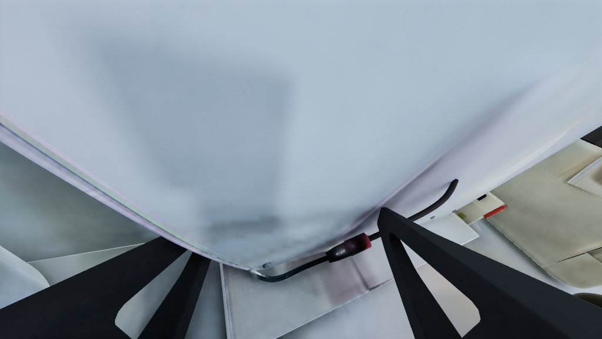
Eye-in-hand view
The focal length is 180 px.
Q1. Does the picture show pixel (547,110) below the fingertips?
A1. no

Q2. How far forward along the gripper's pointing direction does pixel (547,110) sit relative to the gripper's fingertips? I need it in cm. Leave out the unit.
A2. 1.8

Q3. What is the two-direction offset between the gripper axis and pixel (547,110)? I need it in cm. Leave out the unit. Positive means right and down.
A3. (13.8, -6.0)

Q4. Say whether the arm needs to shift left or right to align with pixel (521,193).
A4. right

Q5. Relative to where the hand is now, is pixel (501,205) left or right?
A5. right

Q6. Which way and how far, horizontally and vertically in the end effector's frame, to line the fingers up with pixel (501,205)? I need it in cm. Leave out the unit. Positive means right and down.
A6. (26.4, 7.5)

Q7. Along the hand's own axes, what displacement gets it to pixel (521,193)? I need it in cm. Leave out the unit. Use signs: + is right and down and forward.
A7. (32.7, 7.9, 12.4)

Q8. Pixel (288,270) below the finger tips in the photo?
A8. yes

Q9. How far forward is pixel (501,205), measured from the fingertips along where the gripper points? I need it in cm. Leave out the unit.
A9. 9.4

